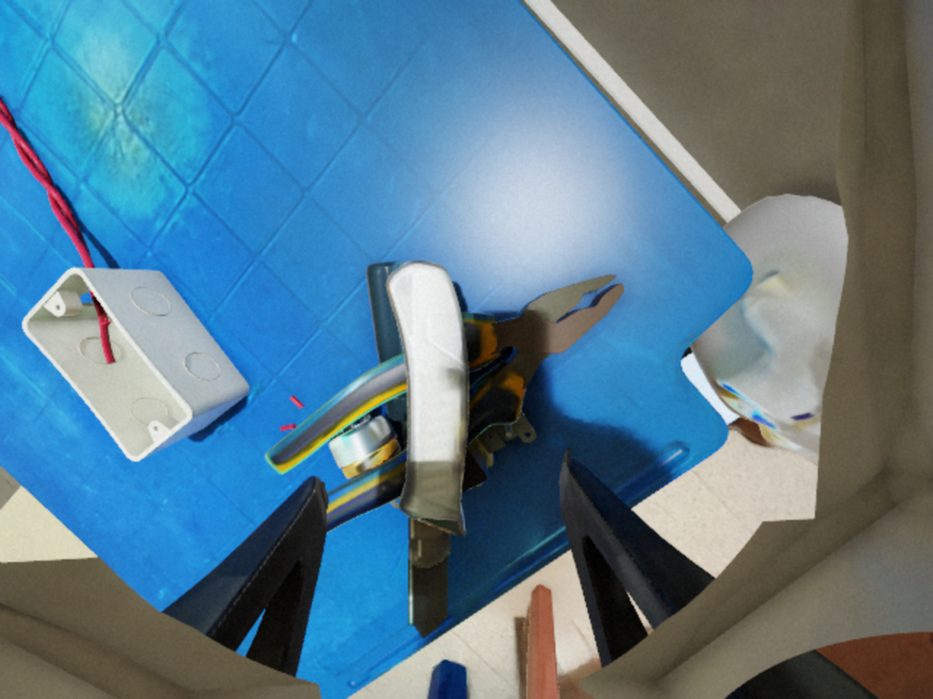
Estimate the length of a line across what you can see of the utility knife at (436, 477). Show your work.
Actual size ≈ 17.9 cm
Edges: (423, 260), (445, 618)
Size in the image = √((445 - 423)² + (618 - 260)²) = 359 px
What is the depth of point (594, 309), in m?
0.182
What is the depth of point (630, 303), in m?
0.194
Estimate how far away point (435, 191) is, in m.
0.197
